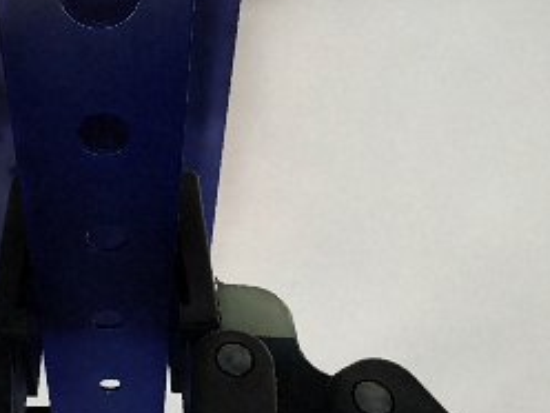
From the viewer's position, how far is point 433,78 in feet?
0.65

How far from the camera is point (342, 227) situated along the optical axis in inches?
9.27

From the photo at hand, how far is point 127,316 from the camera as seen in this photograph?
0.397 ft

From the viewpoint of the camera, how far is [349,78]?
7.57 inches

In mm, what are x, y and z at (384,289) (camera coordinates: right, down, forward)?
(37, 29, 263)

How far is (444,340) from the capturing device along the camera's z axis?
293mm

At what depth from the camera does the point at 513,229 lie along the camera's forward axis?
25.0 cm

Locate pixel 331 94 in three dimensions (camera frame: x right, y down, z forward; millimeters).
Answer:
(15, -31, 195)

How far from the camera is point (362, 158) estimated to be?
21.5 centimetres

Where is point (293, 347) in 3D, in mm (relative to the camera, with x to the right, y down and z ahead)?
(2, 21, 110)

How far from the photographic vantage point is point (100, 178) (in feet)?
0.32

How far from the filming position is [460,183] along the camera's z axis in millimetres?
229
